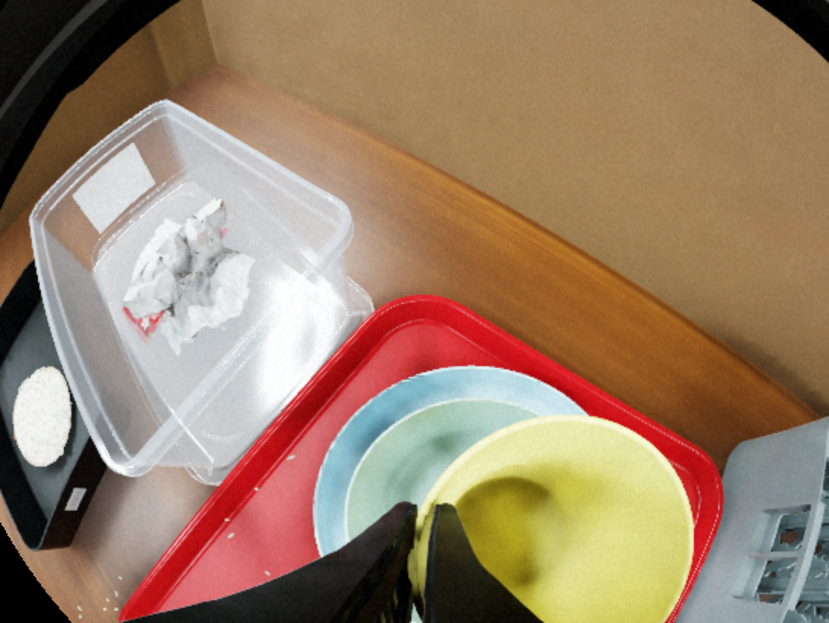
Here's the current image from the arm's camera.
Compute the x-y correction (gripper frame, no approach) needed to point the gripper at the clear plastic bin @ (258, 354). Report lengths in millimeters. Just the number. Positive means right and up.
[-89, 20]
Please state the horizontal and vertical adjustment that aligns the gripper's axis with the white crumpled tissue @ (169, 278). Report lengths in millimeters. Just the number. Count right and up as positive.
[-206, 51]
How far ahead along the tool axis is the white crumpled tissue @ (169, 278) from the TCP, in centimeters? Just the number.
13.0
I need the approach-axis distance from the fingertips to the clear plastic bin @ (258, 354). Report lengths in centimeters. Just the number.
7.5
